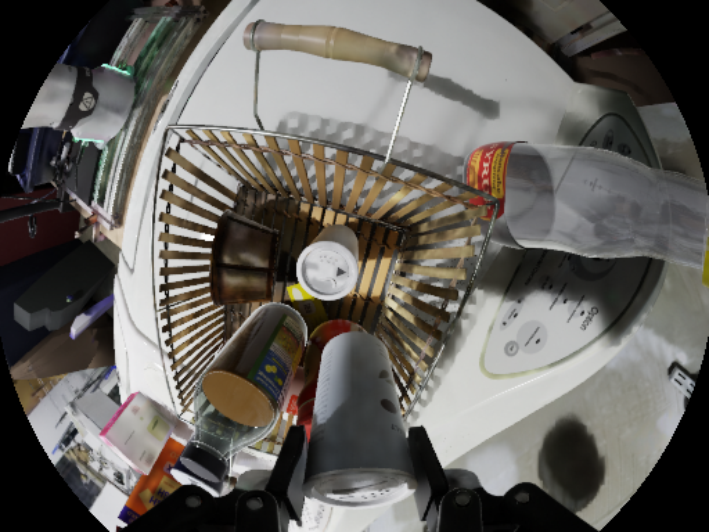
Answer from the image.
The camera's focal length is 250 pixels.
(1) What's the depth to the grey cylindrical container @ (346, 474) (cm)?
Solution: 5.7 centimetres
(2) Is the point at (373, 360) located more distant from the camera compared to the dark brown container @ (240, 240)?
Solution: No
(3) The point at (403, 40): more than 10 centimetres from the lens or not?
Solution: Yes
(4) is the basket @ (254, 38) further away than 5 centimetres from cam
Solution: Yes
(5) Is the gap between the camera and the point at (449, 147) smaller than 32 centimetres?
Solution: Yes
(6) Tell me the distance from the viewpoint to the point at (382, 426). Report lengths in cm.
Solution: 7.7 centimetres
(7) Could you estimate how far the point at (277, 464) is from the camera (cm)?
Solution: 6.3 centimetres
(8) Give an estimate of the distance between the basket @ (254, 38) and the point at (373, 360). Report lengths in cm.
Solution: 18.9 centimetres
